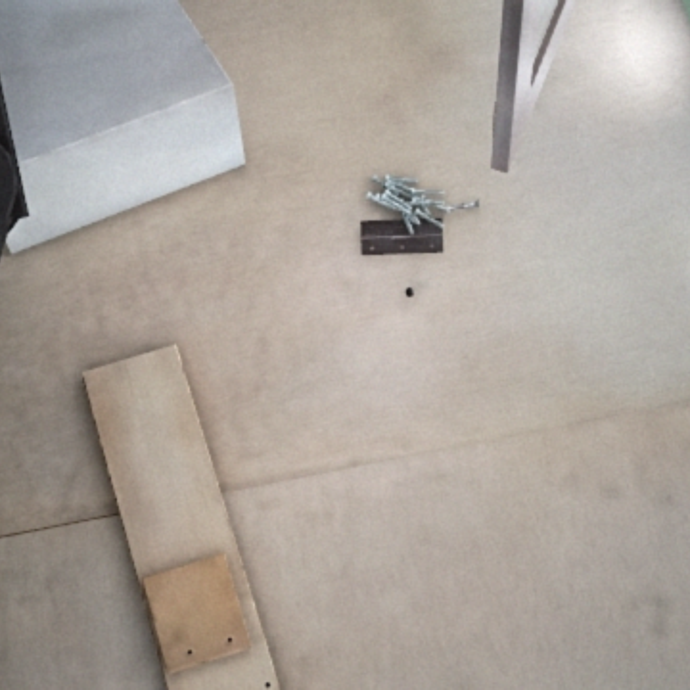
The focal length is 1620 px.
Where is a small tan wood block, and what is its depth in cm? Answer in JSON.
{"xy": [177, 597], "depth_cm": 127.0}
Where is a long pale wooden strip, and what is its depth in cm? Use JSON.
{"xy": [146, 439], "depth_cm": 133.8}
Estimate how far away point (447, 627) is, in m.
1.266
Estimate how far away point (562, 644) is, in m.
1.253
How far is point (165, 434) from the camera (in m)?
1.339
